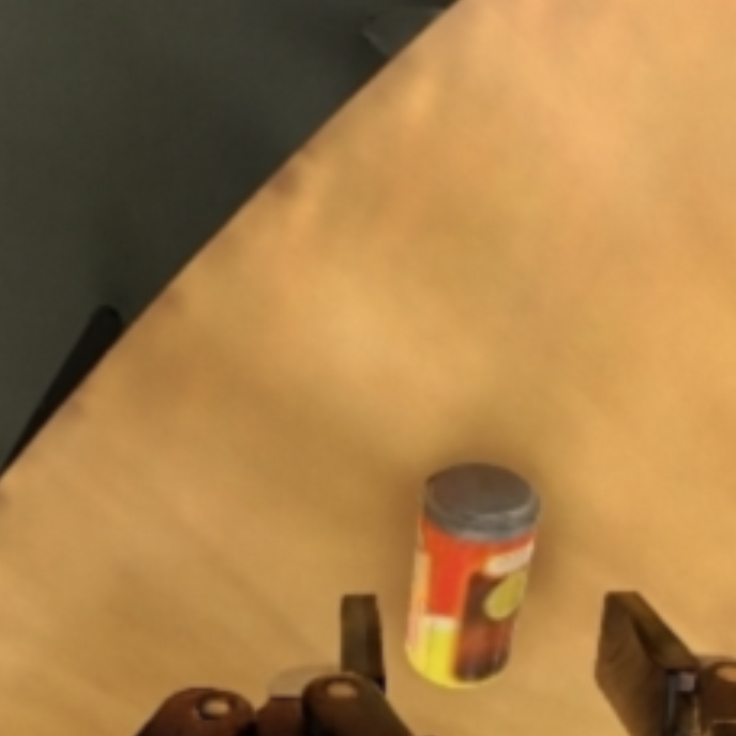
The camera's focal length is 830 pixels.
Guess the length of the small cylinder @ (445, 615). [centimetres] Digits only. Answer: 5.5
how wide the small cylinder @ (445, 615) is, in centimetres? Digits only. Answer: 2.6
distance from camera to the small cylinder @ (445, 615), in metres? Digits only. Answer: 0.187
